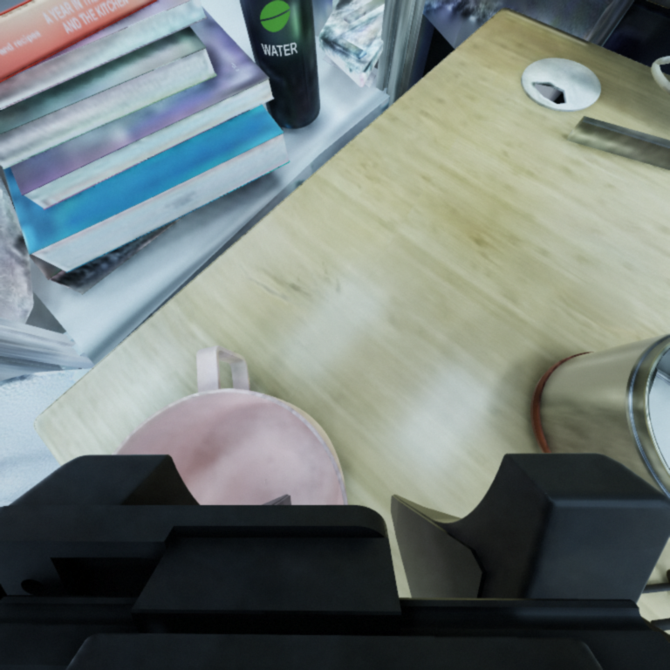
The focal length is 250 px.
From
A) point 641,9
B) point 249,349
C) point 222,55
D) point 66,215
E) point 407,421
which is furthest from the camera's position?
point 641,9

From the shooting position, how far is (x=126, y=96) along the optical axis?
25.0 centimetres

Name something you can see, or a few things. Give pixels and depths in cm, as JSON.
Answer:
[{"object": "stacked book", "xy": [154, 28], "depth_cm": 23.8}, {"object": "blue book", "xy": [59, 229], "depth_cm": 24.7}, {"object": "purple book", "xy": [154, 123], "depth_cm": 25.7}]

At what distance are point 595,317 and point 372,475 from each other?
24.4 cm

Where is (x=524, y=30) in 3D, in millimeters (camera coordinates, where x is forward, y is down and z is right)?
(345, -415, 258)

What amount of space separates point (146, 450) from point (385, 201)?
0.965 feet

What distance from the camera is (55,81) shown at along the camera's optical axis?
0.228m

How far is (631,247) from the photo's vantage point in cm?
24.9

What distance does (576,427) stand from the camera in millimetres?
163

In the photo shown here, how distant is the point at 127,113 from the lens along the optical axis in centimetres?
26.0

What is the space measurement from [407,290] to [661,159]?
1.024 ft

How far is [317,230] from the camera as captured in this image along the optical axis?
264 mm

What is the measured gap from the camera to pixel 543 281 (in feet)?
0.793

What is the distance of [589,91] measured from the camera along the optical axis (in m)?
0.306

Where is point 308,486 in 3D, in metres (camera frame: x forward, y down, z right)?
(0.195, 0.117, -0.021)

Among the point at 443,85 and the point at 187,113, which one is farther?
the point at 443,85

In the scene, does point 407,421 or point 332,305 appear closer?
point 407,421

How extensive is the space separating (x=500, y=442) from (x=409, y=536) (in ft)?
0.466
